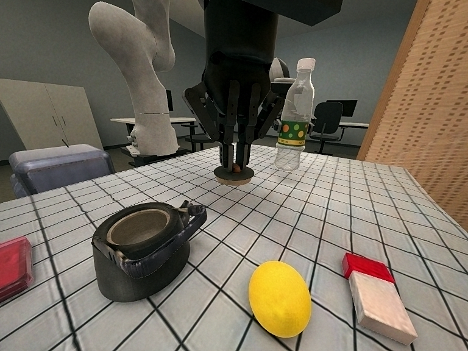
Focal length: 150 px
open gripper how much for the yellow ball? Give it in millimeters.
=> ~48 mm.
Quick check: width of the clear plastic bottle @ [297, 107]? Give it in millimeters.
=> ~62 mm.
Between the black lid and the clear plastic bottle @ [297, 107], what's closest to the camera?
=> The black lid.
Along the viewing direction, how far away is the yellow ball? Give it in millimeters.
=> ~112 mm.
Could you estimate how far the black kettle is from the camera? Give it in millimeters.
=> ~208 mm.
